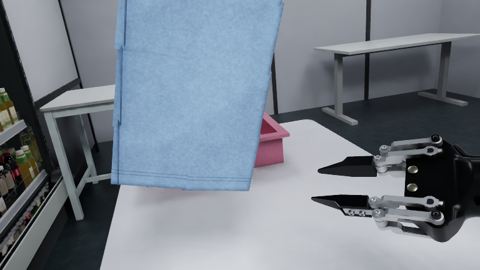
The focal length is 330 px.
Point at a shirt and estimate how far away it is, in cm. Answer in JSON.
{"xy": [210, 84], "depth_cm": 35.3}
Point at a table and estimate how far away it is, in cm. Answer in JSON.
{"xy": [86, 100], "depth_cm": 192.2}
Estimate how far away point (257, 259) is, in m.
0.48
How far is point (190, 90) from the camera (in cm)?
35.0
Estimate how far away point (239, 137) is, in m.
0.38
